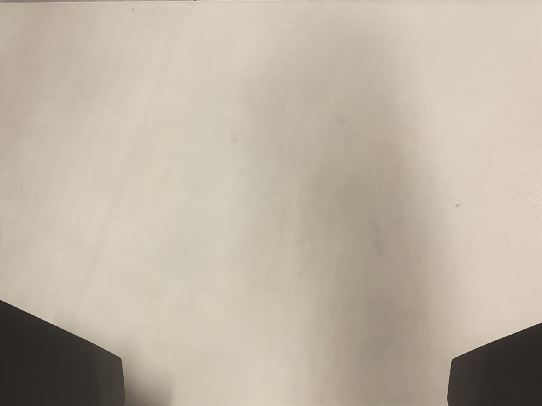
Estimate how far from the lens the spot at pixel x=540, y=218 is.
374 millimeters
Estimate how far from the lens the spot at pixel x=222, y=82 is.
459 millimeters
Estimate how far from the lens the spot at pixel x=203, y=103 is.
445 millimeters
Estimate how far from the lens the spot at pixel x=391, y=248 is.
362 millimeters
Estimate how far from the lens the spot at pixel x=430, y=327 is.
330 millimeters
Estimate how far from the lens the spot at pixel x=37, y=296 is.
347 millimeters
